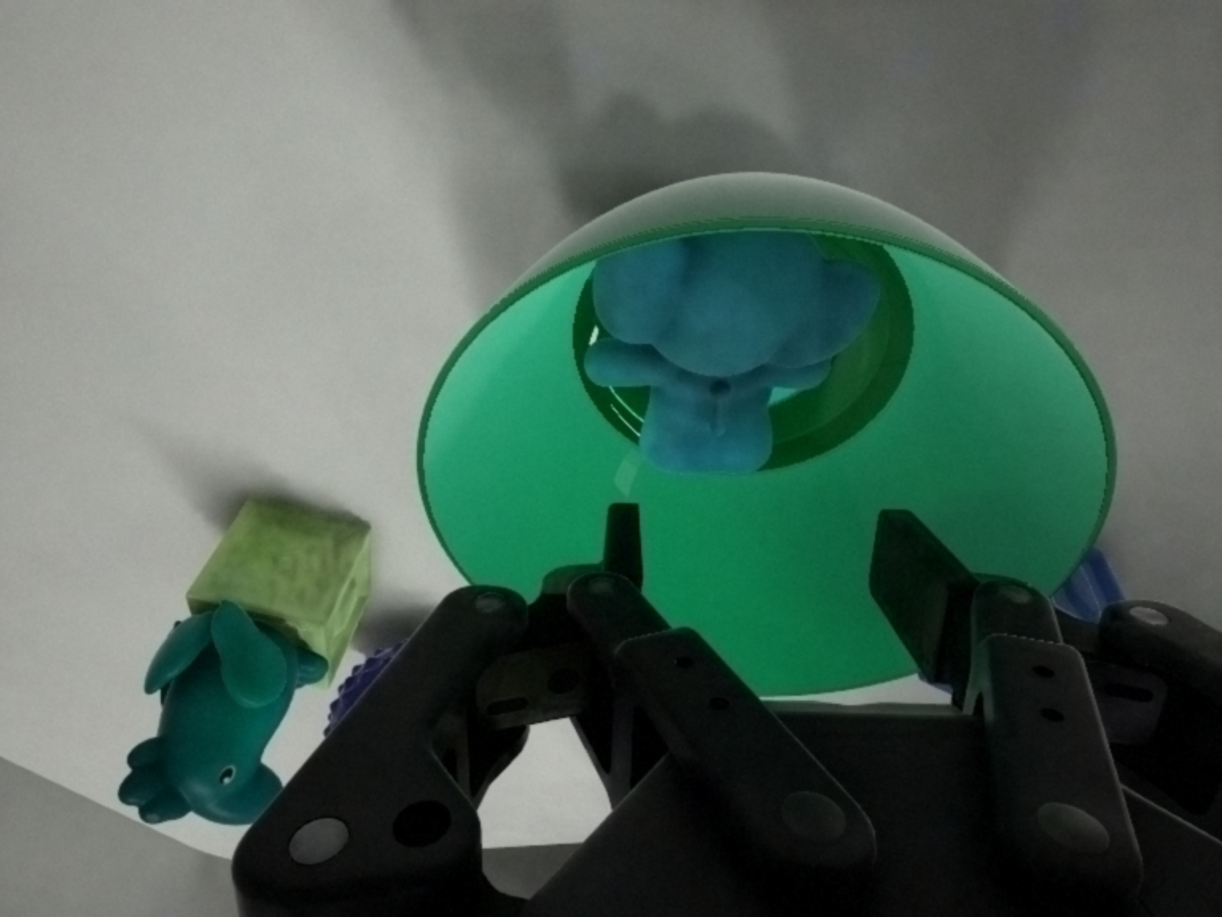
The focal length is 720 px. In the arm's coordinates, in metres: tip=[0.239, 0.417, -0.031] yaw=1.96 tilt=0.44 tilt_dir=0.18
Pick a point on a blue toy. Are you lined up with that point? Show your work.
Blue toy: pixel (750, 323)
Spot straight below the gripper: (746, 400)
Gap right in the image ≈ -0.004 m
Gap up in the image ≈ 0.032 m
Image right, in the arm's axes = (cos(yaw), sin(yaw)) = (cos(1.96), sin(1.96)) = (-0.379, 0.925)
Image up, in the arm's axes = (-sin(yaw), cos(yaw)) = (-0.925, -0.379)
Move = gap right × image right + gap up × image up = -0.004 × (-0.379, 0.925) + 0.032 × (-0.925, -0.379) = (-0.028, -0.016) m
Goal = tip + move = (0.239, 0.417) + (-0.028, -0.016) = (0.211, 0.401) m
Distance to move = √((-0.028)² + (-0.016)²) = 0.032 m
Lined up (within 0.02 m)? 0.032 ≥ 0.02, so no
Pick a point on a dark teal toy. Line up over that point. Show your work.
Dark teal toy: pixel (215, 683)
Spot straight below the gripper: (746, 400)
Gap right in the image ≈ -0.174 m
Gap up in the image ≈ -0.109 m
Image right, in the arm's axes = (cos(yaw), sin(yaw)) = (cos(1.96), sin(1.96)) = (-0.379, 0.925)
Image up, in the arm's axes = (-sin(yaw), cos(yaw)) = (-0.925, -0.379)
Move = gap right × image right + gap up × image up = -0.174 × (-0.379, 0.925) + (-0.109) × (-0.925, -0.379) = (0.167, -0.120) m
Goal = tip + move = (0.239, 0.417) + (0.167, -0.120) = (0.406, 0.297) m
Distance to move = √(0.167² + (-0.120)²) = 0.206 m
Lined up before the move (within 0.02 m)? 0.206 ≥ 0.02, so no
